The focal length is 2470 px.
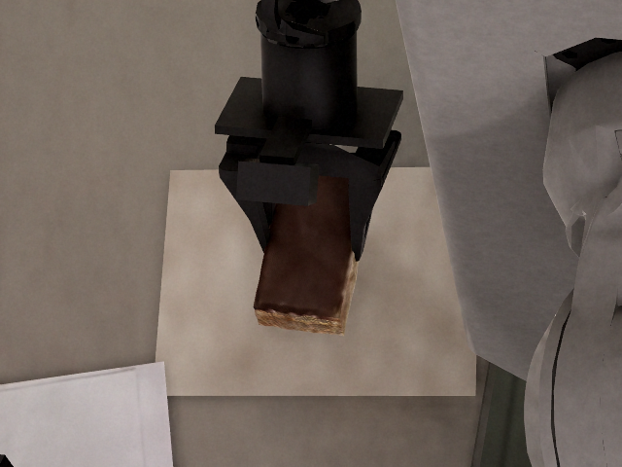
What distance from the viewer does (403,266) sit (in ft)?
5.193

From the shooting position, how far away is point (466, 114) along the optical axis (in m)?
1.060

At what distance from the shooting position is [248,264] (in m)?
1.598

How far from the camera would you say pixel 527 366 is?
133.1cm

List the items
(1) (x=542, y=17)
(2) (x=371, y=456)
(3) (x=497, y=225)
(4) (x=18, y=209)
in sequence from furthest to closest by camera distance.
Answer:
(4) (x=18, y=209) → (2) (x=371, y=456) → (3) (x=497, y=225) → (1) (x=542, y=17)

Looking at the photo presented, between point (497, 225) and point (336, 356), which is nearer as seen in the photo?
point (497, 225)

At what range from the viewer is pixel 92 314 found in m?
1.600

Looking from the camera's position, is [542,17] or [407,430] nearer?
[542,17]

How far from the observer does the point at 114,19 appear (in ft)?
5.539

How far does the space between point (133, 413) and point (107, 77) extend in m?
0.245

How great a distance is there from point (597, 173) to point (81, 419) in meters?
0.648

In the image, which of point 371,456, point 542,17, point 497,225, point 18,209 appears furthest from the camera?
point 18,209

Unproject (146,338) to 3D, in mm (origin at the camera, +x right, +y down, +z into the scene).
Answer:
(-106, 67, 1589)

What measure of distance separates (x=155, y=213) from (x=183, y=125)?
6.6cm

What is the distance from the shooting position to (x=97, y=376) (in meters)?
1.578

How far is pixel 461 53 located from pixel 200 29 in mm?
683

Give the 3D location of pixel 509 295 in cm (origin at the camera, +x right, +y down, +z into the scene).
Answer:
(10.0, 3.1, 124.2)

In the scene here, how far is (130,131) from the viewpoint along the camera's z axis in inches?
65.01

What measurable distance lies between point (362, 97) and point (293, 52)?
0.249 ft

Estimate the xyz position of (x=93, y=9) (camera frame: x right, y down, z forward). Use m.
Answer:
(-0.149, -0.154, 1.694)

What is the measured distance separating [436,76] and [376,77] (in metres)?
0.613

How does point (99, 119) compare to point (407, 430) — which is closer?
point (407, 430)

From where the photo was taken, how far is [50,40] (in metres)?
1.688
